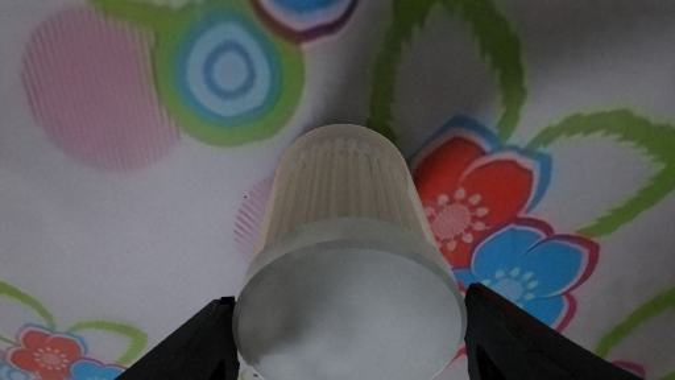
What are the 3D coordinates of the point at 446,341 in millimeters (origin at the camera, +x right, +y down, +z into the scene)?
(26, 36, 92)

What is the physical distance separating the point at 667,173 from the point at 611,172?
0.023 meters

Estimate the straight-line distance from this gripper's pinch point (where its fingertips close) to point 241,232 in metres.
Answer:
0.080

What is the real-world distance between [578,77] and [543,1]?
0.097ft

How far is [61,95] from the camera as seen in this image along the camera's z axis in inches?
5.28

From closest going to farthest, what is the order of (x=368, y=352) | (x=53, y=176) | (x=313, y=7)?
(x=368, y=352) → (x=313, y=7) → (x=53, y=176)

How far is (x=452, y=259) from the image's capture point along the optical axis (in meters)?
0.171

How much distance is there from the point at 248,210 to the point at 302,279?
0.268 ft

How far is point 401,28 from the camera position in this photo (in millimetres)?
125

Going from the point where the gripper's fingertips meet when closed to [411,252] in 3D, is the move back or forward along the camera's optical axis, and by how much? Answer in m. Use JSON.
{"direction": "back", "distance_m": 0.017}

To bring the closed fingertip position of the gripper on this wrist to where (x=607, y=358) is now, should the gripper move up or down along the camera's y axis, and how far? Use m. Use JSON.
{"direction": "down", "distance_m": 0.058}

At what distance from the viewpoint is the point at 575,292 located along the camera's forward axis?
0.180 m

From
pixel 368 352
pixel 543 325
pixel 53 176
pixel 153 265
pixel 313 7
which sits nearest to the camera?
pixel 543 325

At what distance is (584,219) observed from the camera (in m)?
0.161

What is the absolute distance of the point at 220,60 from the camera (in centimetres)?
12.9

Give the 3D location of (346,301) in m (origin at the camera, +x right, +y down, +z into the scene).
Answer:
(0.002, 0.025, 0.084)

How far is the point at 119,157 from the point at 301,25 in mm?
85

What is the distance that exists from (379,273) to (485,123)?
8.6cm

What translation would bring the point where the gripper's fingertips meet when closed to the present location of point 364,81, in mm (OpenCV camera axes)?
(7, -68, 37)

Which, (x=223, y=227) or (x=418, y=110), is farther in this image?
(x=223, y=227)

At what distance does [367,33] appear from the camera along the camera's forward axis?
12.6 cm

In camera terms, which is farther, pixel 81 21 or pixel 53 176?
pixel 53 176

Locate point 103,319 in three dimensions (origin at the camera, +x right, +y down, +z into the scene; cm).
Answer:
(-11.4, 6.3, 18.6)

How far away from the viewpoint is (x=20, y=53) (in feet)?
0.418

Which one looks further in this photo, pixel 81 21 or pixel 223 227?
pixel 223 227

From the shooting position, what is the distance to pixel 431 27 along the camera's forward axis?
0.410ft

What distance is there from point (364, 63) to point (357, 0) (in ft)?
0.064
